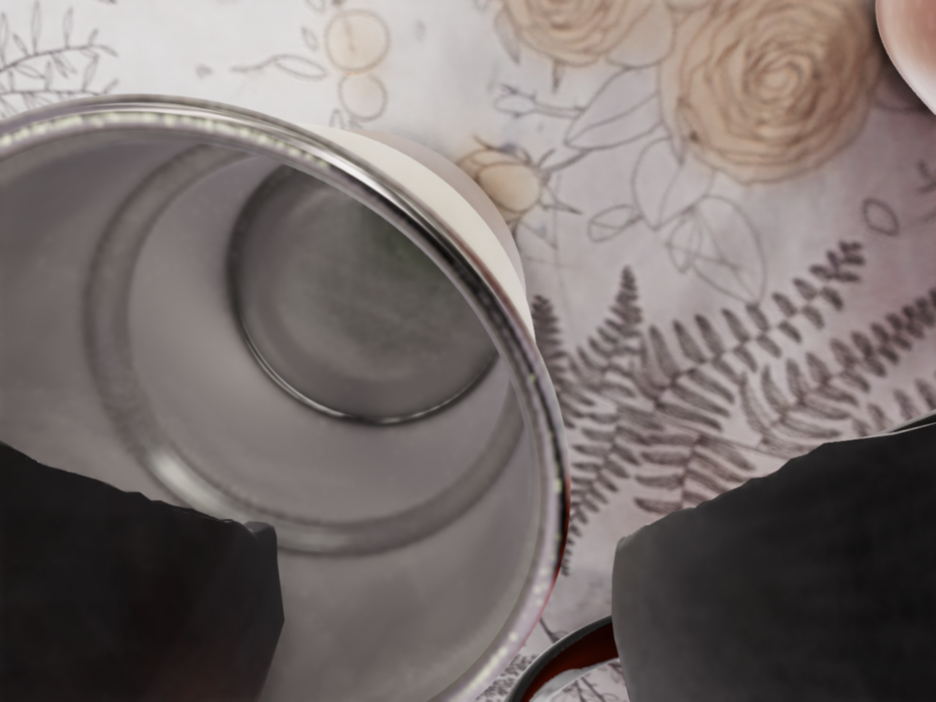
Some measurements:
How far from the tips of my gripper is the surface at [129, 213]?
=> 6.8 cm
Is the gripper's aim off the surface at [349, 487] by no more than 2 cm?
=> no
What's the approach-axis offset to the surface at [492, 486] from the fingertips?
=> 3.3 cm
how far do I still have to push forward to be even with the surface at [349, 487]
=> 5.3 cm
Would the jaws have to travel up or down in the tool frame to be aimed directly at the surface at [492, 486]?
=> down
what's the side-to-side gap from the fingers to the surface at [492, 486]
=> 0.8 cm right
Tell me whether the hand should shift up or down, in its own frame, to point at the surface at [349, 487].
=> down
